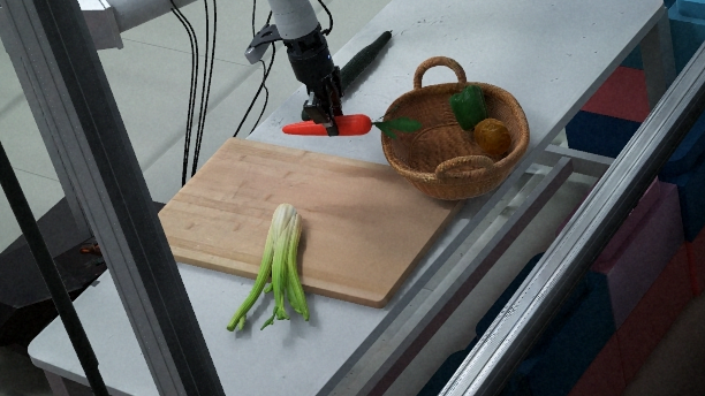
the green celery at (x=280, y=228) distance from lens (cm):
322
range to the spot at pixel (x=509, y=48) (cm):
363
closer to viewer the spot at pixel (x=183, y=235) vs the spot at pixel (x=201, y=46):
spot at pixel (x=183, y=235)
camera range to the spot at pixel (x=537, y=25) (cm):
368
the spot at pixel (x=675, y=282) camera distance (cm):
366
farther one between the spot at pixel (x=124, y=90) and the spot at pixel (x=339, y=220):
spot at pixel (x=124, y=90)
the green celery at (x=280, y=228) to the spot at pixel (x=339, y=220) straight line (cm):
12
